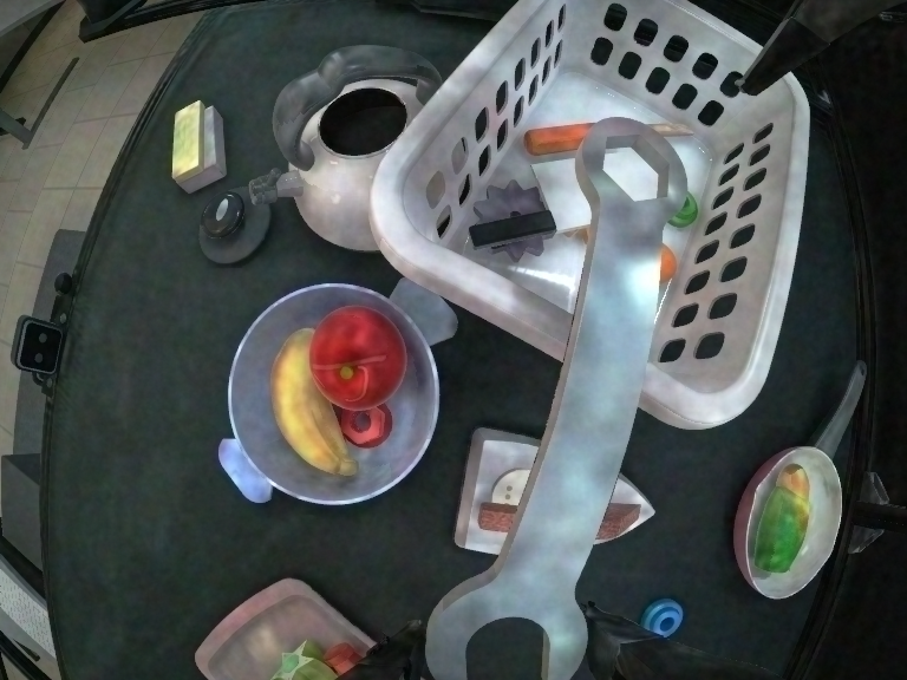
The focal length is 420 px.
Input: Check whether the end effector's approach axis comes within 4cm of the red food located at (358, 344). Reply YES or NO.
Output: NO
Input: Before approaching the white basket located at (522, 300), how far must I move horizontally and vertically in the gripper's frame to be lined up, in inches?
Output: right 0.5in, up 3.6in
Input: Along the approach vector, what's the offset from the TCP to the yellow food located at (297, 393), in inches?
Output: 5.0in
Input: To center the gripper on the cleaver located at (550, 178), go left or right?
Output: right
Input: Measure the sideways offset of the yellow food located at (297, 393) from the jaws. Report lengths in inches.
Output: left 4.1in
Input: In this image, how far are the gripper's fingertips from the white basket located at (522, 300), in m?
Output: 0.115m
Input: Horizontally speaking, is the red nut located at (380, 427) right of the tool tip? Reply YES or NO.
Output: NO
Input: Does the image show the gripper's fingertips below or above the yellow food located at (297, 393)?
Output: below
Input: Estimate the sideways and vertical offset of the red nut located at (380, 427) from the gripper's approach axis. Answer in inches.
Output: left 2.3in, up 0.5in
